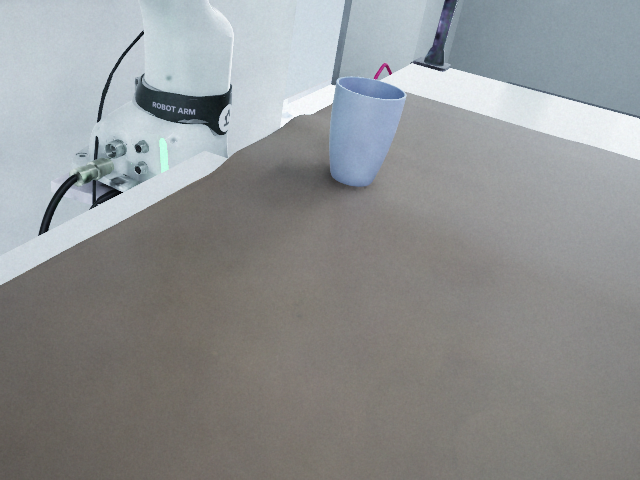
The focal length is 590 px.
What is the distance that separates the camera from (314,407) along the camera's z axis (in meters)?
0.39

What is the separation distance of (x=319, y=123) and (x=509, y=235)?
0.33 meters

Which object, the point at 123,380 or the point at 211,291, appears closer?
the point at 123,380

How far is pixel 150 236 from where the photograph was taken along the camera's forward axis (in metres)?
0.54

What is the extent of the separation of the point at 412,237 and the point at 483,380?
0.648 feet

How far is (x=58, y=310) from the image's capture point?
0.43 m

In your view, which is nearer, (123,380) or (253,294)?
(123,380)

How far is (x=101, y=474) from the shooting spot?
1.067ft

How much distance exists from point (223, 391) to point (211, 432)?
0.04m

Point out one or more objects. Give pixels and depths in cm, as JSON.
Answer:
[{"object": "blue cup", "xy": [370, 136], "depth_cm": 63.4}]

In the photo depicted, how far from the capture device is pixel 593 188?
2.684 feet

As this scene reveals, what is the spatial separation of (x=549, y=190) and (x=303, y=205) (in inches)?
13.94

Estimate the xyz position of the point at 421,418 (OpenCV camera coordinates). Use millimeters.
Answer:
(68, 120, 400)

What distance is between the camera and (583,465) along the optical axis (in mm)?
388

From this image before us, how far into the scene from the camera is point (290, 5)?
1.95m

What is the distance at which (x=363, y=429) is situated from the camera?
0.38m

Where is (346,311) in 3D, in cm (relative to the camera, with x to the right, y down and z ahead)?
(2.2, 5.9, 49.0)

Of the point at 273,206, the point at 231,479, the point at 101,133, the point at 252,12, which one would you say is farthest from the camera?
the point at 252,12
